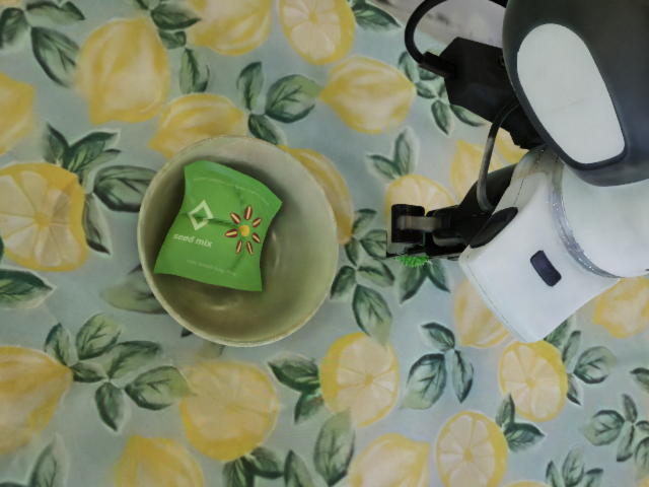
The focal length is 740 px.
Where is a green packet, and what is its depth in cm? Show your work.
Position in the image: (216, 236)
Edge pixels: (206, 282), (233, 169)
Apparent size = sqrt((233 - 206)^2 + (282 - 169)^2) = 116 px
Physical size ≈ 8.4 cm
Depth = focal length * physical size / apparent size = 740 * 8.4 / 116 = 53.6 cm
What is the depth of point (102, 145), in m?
0.53
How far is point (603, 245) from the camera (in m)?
0.39
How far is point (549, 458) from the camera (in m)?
0.67
